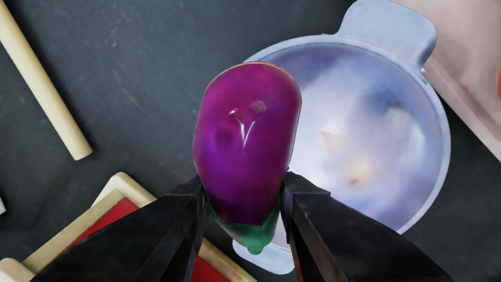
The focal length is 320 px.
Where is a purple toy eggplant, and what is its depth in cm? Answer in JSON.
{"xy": [236, 104], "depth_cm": 9.1}
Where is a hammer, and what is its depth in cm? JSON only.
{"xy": [20, 44], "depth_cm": 22.0}
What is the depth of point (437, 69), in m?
0.169
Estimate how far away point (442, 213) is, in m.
0.209
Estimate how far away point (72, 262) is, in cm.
6.7
